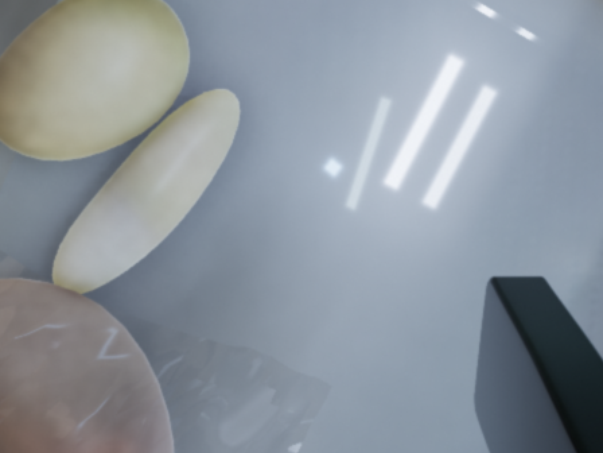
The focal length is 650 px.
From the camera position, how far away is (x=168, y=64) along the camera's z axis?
148mm

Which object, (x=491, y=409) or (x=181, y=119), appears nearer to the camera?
(x=491, y=409)

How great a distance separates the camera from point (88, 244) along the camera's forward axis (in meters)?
0.16

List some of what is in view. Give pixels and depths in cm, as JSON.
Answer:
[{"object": "pale oval produce", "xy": [86, 70], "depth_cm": 14.2}]

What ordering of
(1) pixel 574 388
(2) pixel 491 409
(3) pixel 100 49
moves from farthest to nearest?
(3) pixel 100 49 > (2) pixel 491 409 > (1) pixel 574 388

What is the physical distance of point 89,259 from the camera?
0.16m

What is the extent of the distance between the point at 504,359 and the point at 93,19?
0.11 meters

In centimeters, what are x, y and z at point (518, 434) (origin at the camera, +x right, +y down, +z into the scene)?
(2.4, 2.3, 6.8)

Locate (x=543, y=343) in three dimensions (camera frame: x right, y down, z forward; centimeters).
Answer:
(2.5, 1.2, 6.5)

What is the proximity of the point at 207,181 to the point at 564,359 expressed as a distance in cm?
11.3

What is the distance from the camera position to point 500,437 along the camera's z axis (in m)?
0.07

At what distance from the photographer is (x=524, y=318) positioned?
70 millimetres

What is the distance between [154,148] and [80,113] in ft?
0.06

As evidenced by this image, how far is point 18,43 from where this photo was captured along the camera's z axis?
0.15 m

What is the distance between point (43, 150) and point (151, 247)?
1.31 inches

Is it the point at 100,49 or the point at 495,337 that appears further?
the point at 100,49

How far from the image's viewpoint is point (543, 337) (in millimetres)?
66

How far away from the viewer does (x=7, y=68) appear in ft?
0.48
